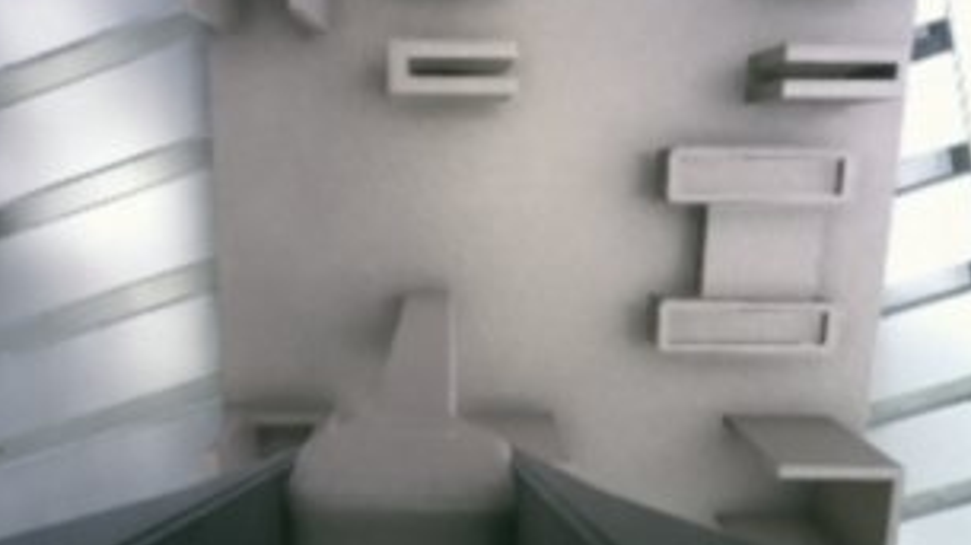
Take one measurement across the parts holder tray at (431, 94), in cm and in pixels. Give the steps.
Real span ≈ 21.7 cm
Opposite edges: (216, 276), (881, 292)
Apparent span = √((881 − 216)² + (292 − 276)²) = 665 px
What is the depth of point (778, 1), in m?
0.201
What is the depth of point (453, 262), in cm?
21.5
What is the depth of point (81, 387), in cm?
24.1
